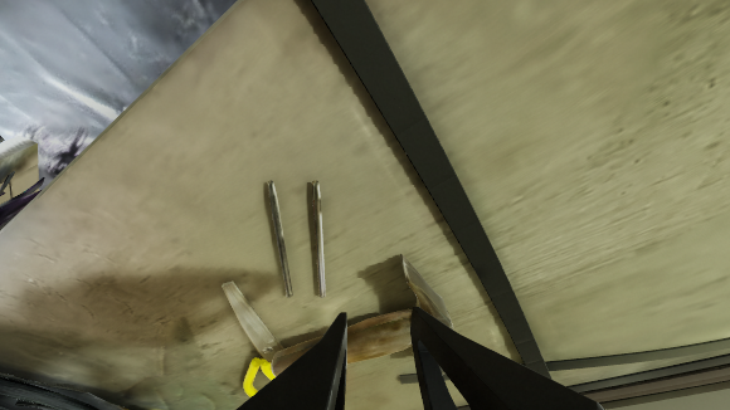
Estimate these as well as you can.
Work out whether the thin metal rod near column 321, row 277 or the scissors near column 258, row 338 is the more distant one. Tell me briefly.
The more distant is the scissors.
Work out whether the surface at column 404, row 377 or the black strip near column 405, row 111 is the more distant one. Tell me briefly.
The more distant is the surface at column 404, row 377.
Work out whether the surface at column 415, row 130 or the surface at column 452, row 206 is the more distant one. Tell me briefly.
The more distant is the surface at column 452, row 206.
